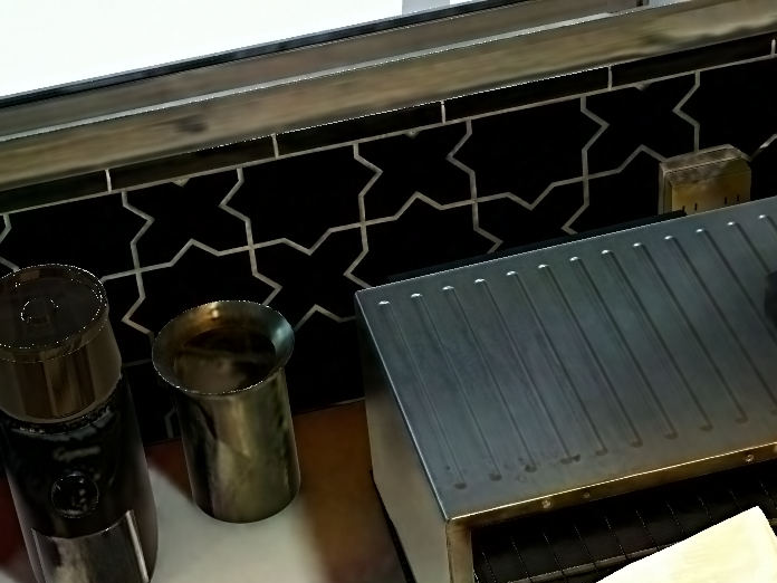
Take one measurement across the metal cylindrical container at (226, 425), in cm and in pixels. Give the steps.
Actual size ≈ 20.9 cm
Opposite edges: (221, 301), (230, 522)
Size in the image = √((230 − 221)² + (522 − 301)²) = 221 px
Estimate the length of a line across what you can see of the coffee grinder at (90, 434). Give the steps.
Actual size ≈ 12.8 cm
Opposite edges: (2, 455), (138, 423)
Size in the image = √((138 − 2)² + (455 − 423)²) = 140 px
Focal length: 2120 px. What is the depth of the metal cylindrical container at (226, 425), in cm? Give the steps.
Distance = focal length × actual size / size in the image = 2120 × 20.9 / 221 = 200.5 cm
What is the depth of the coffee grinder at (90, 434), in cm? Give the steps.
Distance = focal length × actual size / size in the image = 2120 × 12.8 / 140 = 193.8 cm
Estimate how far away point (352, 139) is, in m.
1.91
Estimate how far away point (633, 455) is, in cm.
165.7
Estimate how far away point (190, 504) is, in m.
2.04
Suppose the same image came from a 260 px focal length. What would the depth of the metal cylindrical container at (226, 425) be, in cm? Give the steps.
Distance = focal length × actual size / size in the image = 260 × 20.9 / 221 = 24.6 cm
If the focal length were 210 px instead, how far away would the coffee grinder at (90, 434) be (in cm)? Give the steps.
Distance = focal length × actual size / size in the image = 210 × 12.8 / 140 = 19.2 cm
